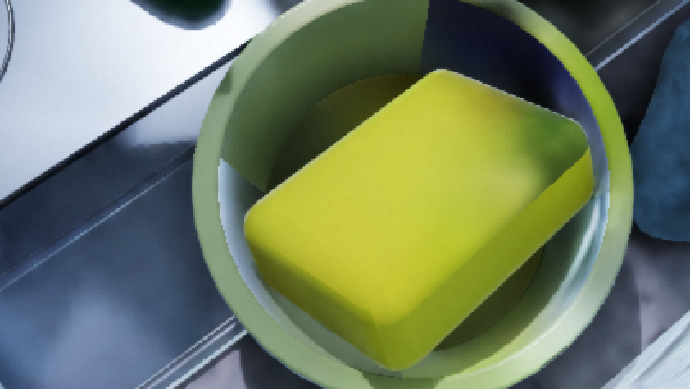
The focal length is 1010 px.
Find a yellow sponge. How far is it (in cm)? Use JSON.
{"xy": [335, 237], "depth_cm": 18.5}
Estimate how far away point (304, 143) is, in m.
0.231
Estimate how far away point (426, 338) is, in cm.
18.0
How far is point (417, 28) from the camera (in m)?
0.224
